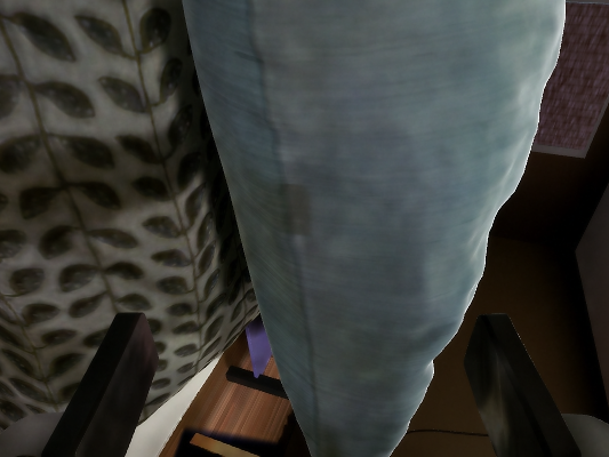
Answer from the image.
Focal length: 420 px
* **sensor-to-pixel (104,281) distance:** 199 mm
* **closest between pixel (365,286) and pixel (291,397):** pixel (365,286)
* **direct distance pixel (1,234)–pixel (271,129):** 123 mm
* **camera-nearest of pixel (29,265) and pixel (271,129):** pixel (271,129)
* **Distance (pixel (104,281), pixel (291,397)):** 113 mm
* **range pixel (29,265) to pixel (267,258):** 103 mm
